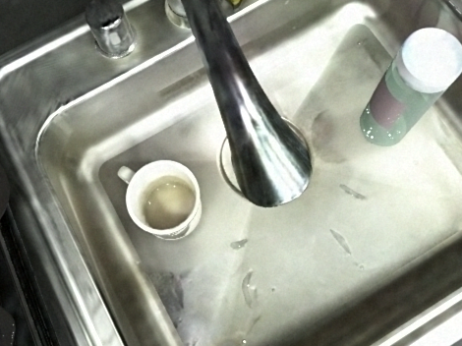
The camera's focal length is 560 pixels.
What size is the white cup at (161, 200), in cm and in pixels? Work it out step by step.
Actual span ≈ 8.1 cm
Opposite edges: (126, 206), (199, 194)
Span in the image = √((199 - 126)² + (206 - 194)²) = 74 px
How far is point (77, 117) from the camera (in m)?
0.652
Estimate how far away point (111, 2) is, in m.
0.586
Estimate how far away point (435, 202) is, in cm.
67.6
